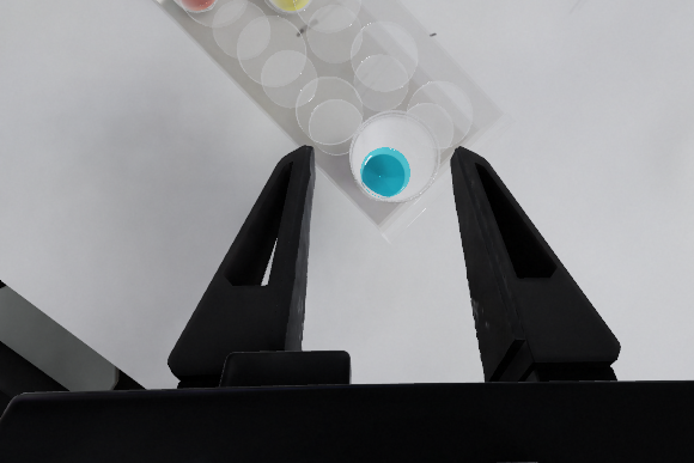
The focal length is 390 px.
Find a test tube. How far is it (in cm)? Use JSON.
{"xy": [396, 156], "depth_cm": 20.0}
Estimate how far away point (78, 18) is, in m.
0.237
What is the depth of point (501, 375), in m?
0.079
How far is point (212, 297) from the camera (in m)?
0.073
